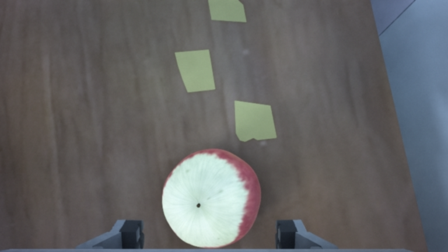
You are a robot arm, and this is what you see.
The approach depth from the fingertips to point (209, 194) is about 3.2 cm.
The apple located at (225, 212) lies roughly 2.9 cm from the fingertips.
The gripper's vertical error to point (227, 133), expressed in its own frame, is 3.3 cm up.
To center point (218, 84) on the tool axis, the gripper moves 0.3 cm to the right and 7.5 cm up.
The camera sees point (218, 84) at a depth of 32.6 cm.
